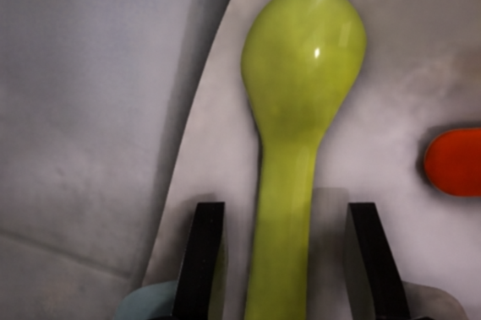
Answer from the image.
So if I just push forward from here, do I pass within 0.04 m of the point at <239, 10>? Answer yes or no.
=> No.
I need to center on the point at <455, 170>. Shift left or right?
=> Right.
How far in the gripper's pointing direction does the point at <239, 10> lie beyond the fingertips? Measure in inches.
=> 0.4 in.
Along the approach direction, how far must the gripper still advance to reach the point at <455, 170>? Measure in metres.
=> 0.006 m.
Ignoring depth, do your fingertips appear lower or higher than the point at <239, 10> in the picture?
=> Lower.
